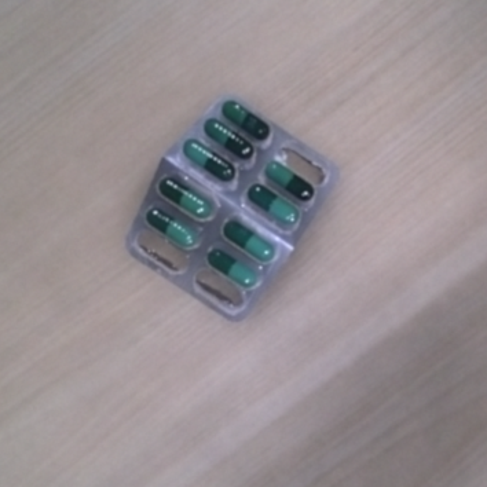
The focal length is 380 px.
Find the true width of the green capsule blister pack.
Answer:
About 0.056 metres
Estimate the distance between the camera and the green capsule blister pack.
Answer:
About 0.128 metres
